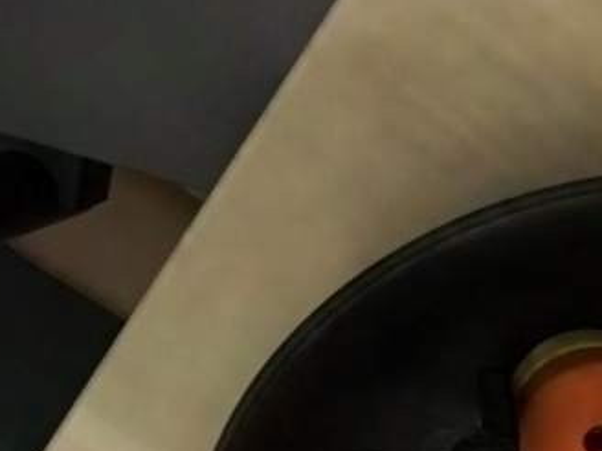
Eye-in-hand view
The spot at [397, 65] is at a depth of seventeen centimetres.
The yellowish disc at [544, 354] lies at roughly fifteen centimetres from the camera.
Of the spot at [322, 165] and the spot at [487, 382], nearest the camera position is the spot at [487, 382].
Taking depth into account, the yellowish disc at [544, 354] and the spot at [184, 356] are nine centimetres apart.
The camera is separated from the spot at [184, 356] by nineteen centimetres.
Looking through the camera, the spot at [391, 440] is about eighteen centimetres away.
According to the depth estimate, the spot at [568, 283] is sixteen centimetres from the camera.
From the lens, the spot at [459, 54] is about sixteen centimetres away.
